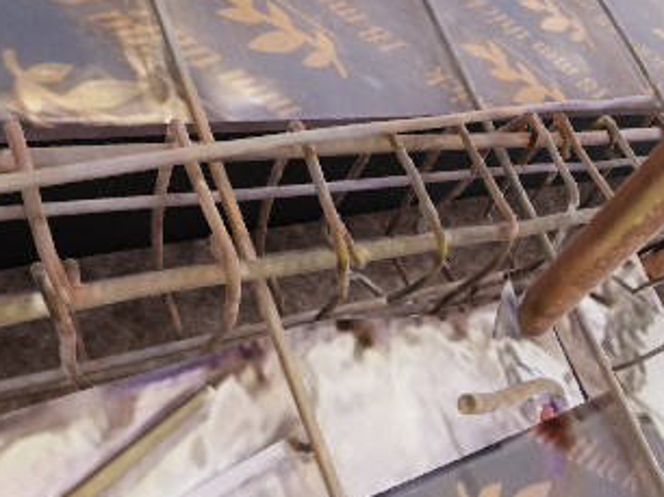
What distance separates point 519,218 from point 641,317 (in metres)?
0.303

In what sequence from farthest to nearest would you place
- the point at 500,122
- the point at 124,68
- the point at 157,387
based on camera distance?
the point at 500,122, the point at 124,68, the point at 157,387

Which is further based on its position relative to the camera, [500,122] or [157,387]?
[500,122]

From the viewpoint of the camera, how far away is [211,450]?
1.551ft

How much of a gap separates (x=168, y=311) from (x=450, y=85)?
0.414 meters

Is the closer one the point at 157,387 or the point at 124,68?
the point at 157,387

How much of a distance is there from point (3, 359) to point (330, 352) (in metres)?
0.348

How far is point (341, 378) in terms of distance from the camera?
0.525 metres

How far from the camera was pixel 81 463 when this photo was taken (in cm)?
44.7

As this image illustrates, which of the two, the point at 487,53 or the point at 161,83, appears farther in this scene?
the point at 487,53

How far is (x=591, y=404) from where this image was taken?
0.582 meters

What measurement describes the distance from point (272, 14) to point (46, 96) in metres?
0.246

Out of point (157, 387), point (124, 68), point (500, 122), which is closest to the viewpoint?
point (157, 387)

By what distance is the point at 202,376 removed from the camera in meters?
0.493

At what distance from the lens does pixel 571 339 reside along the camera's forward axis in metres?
0.630

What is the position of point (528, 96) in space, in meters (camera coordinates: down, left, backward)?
(-0.198, -0.260, -0.772)

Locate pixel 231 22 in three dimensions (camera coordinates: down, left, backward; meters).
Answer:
(-0.222, 0.091, -0.661)

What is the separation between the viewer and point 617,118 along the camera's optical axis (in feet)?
2.856

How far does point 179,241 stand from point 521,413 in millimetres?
454

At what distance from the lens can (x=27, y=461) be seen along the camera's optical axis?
0.440 metres

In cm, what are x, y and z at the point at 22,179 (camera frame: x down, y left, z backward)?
(-3.9, 18.1, -42.2)

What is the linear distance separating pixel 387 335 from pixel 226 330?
0.143 meters

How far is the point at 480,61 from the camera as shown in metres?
0.771
